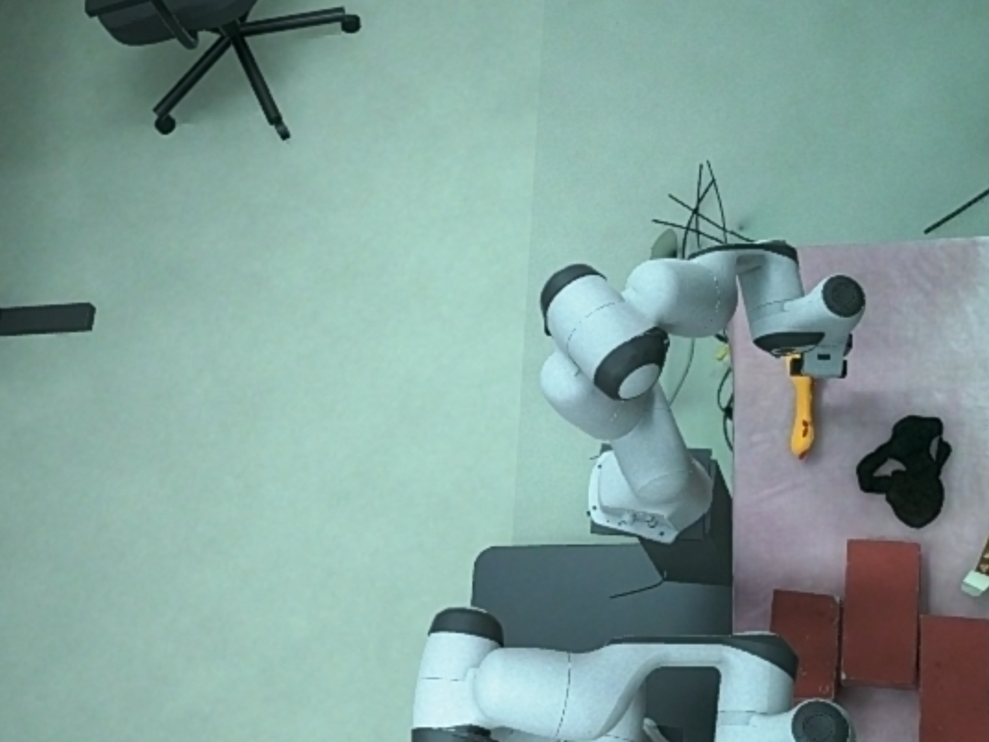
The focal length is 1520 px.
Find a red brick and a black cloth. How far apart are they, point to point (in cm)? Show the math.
Red brick: pixel (964, 667), depth ≈ 242.6 cm
Black cloth: pixel (903, 493), depth ≈ 260.1 cm
Difference across the image ≈ 27.0 cm
Depth difference = 260.1 - 242.6 = 17.5 cm
Total distance = √(difference across the image² + depth difference²) = √(27.0² + 17.5²) = 32.2 cm
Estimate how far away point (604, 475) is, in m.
2.692
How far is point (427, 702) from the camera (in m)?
1.983
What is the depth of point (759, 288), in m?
2.369
